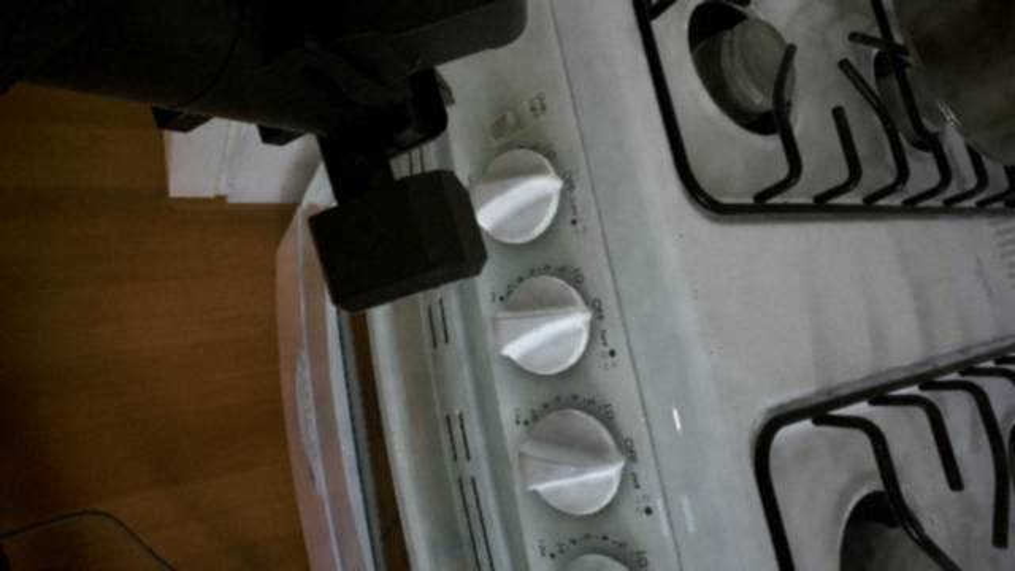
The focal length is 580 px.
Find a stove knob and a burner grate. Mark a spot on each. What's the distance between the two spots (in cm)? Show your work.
Stove knob: pixel (559, 325), depth ~ 28.1 cm
Burner grate: pixel (817, 419), depth ~ 30.2 cm
Offset across the image ~ 14.6 cm
Depth offset = 30.2 - 28.1 = 2.1 cm
Total distance = sqrt(offset across the image**2 + depth offset**2) = sqrt(14.6**2 + 2.1**2) = 14.8 cm
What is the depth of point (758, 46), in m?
0.379
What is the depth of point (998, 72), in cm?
37.1
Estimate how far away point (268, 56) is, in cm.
15.5
